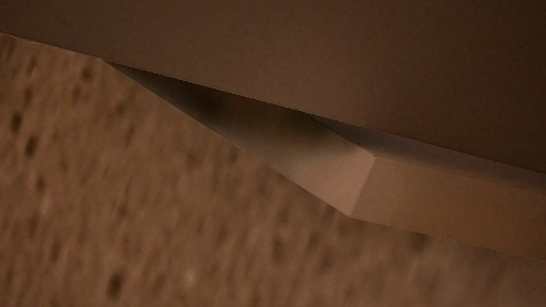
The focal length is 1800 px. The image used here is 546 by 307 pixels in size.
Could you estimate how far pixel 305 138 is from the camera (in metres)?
0.474

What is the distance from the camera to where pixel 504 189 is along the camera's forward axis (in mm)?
478

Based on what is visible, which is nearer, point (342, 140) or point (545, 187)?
point (342, 140)

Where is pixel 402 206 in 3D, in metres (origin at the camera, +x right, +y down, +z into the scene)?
(0.033, 0.014, 0.461)

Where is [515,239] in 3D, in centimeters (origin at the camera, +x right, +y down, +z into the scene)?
(6.6, 2.3, 48.7)

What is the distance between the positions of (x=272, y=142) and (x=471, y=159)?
2.30 inches

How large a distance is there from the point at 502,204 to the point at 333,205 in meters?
0.050

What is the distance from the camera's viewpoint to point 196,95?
0.519m

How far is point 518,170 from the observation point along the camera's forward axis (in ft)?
1.688

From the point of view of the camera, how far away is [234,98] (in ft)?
1.653

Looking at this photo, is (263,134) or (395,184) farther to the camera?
(263,134)

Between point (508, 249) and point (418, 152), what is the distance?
3.7 cm

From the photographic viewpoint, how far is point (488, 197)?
47.6 cm

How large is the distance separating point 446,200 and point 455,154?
36 millimetres

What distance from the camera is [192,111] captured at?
51.9 cm

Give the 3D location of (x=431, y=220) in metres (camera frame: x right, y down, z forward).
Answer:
(0.041, 0.017, 0.468)

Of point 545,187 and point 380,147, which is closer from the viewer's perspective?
point 380,147

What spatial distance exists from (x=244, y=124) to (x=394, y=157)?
0.185 feet

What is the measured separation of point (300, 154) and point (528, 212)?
0.065 meters

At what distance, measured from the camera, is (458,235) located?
475 millimetres

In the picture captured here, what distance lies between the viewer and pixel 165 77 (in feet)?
1.754
